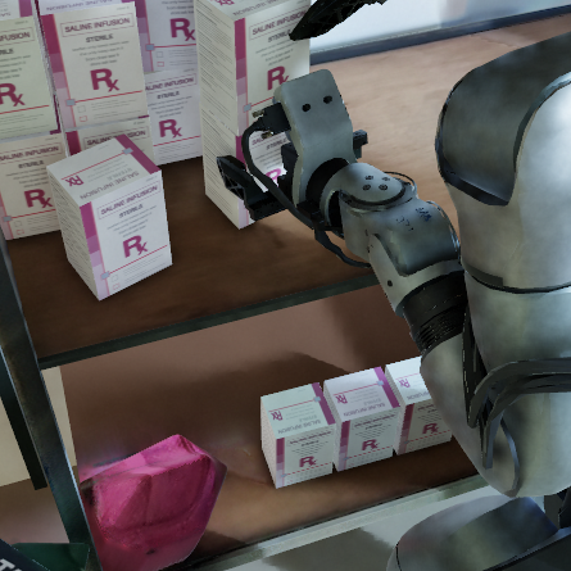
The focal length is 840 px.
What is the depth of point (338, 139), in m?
0.66
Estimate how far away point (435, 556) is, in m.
0.66
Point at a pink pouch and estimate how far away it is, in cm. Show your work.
Position in the image: (172, 501)
Opposite edges: (133, 455), (185, 559)
Span in the image = √((185 - 133)² + (559 - 455)²) = 116 px
True span ≈ 13.3 cm
Depth = focal length · true span / span in the image = 840 · 13.3 / 116 = 96.3 cm
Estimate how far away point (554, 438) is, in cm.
44.6
